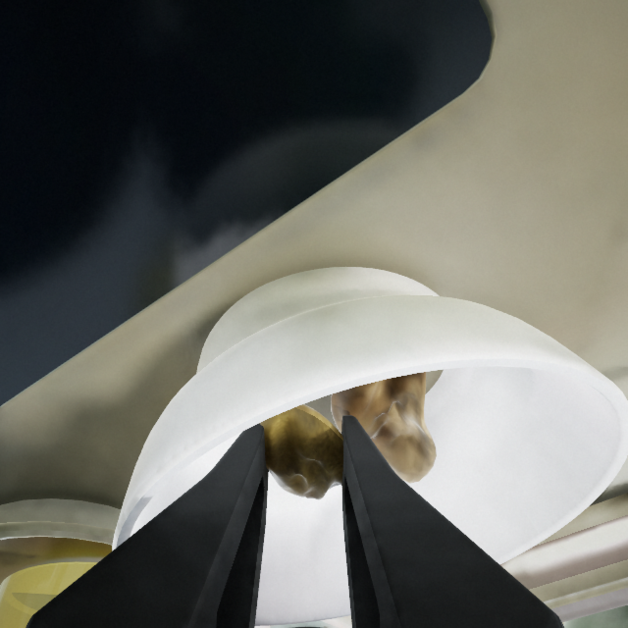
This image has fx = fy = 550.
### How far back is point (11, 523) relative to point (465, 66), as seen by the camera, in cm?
8.6 cm

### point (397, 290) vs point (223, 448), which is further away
point (223, 448)

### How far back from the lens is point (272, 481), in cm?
16.5 cm

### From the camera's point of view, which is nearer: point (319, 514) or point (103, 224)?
point (103, 224)

